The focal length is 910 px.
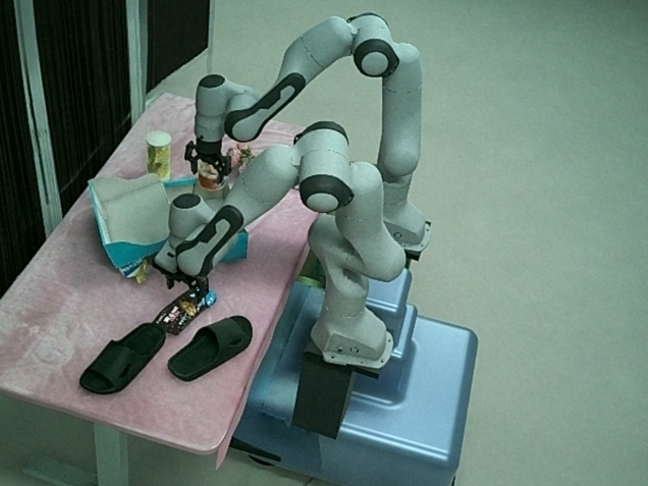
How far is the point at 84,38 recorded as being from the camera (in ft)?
10.18

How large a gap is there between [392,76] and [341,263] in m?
0.55

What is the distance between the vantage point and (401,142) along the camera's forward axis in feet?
8.25

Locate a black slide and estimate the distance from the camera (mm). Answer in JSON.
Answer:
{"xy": [202, 346], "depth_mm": 2389}

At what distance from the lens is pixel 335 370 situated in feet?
8.05

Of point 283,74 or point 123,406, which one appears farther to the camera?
point 283,74

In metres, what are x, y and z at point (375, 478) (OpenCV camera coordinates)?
(0.157, 0.720, 2.763)

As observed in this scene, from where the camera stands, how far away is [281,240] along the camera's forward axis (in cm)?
275.8

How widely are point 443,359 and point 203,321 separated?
87.1cm

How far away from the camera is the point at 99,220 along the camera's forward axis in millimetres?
2541

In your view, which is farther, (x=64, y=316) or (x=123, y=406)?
(x=64, y=316)

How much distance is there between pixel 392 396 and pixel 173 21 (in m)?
2.04

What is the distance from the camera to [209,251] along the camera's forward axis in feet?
6.91

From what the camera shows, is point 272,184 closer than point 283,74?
Yes

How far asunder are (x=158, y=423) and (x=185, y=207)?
534 mm

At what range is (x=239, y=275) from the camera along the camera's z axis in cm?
262.4

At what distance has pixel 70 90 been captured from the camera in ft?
10.21

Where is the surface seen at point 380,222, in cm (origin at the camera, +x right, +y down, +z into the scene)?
(13.2, -4.8, 212.3)
